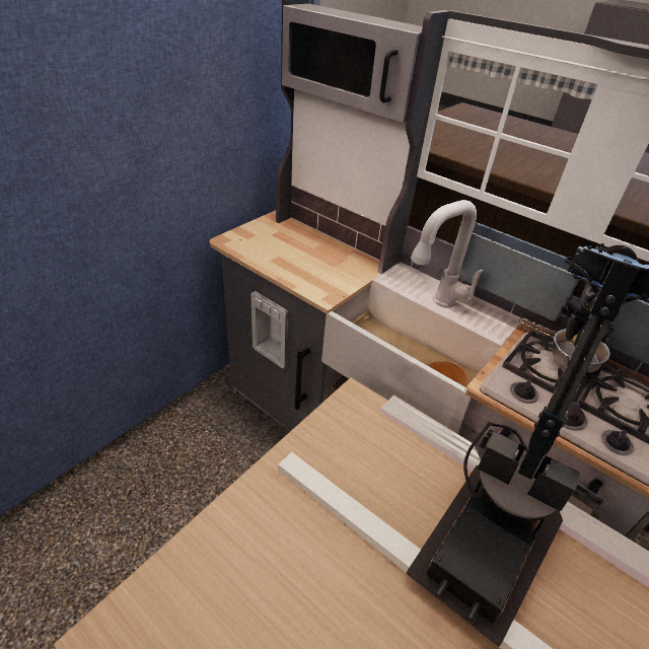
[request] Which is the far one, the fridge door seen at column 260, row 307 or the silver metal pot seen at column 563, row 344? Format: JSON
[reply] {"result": "fridge door"}
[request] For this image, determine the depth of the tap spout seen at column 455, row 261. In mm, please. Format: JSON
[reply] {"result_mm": 1008}
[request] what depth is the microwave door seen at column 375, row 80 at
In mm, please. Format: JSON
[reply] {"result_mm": 937}
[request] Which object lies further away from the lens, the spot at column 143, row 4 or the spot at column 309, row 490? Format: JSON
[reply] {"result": "spot at column 143, row 4"}
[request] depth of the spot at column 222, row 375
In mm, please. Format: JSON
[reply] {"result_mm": 1587}
